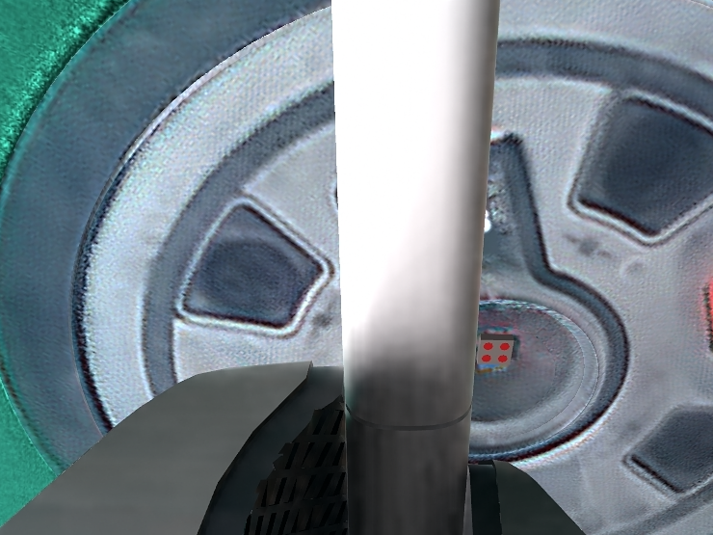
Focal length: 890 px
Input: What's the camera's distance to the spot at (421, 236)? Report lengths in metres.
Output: 0.066 metres.
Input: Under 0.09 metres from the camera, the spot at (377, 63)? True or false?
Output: True.
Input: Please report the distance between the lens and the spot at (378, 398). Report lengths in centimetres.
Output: 7.5 centimetres.
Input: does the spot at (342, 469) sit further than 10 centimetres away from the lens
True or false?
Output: False.
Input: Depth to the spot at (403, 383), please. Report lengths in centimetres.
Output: 7.3 centimetres.
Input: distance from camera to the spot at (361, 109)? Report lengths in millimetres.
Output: 61 millimetres.
